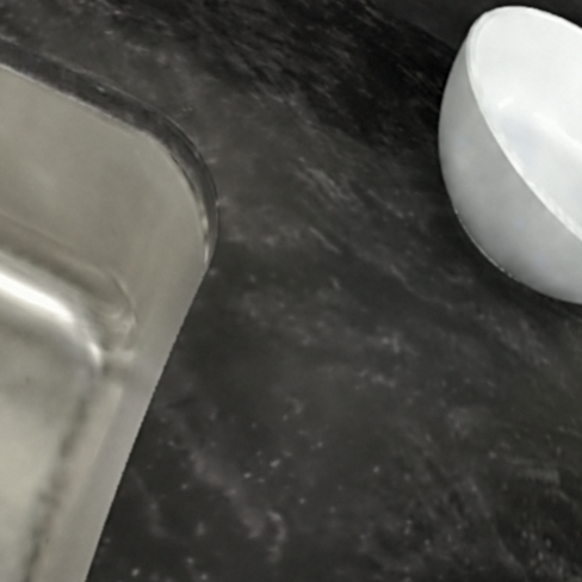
Which of these is closer to the viewer: the spot at pixel (x=384, y=395) or the white bowl located at (x=570, y=205)? The spot at pixel (x=384, y=395).
Depth of the spot at pixel (x=478, y=495) from the viewer (cm)? Approx. 16.6 centimetres.
Tell me the distance from the viewpoint to the spot at pixel (x=389, y=400). Give it in cm. Approx. 17.1 centimetres.
What depth does the camera see the spot at pixel (x=388, y=446) at (cm)? Approx. 16.4 centimetres.
If I drew a straight line from the spot at pixel (x=388, y=446) to the white bowl located at (x=570, y=205), how long would it be (cm)? Approx. 13.3 centimetres.
